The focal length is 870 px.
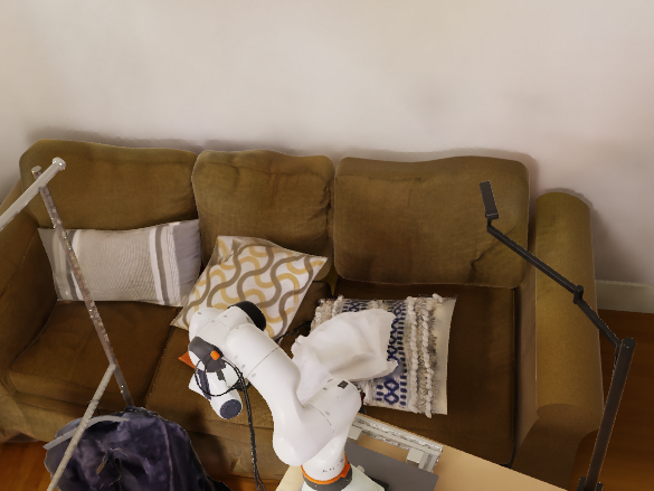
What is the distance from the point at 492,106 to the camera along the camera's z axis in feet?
10.169

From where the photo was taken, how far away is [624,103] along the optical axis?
9.844 feet

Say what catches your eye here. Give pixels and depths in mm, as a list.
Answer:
- fringed blue patterned pillow [408,384]: 2830 mm

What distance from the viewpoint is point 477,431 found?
2825 mm

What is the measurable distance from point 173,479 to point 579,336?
1.363 meters

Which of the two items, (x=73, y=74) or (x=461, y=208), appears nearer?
(x=461, y=208)

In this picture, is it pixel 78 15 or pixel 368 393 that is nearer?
pixel 368 393

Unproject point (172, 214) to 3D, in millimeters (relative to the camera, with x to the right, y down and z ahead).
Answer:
(-590, -120, 3310)

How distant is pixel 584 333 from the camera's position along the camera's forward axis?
2.815 meters

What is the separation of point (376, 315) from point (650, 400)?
125.3 centimetres

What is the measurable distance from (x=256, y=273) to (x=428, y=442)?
91.5 centimetres

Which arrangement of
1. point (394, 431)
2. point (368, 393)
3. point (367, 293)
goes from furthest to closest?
point (367, 293), point (368, 393), point (394, 431)

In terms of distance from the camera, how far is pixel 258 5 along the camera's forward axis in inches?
116.48

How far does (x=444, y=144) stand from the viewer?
325.7cm

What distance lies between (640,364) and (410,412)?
1.175 metres

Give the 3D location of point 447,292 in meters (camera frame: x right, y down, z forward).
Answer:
(0.448, 0.174, 3.235)

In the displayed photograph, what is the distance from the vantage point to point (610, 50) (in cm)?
286.5

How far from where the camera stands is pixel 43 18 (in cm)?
314.6
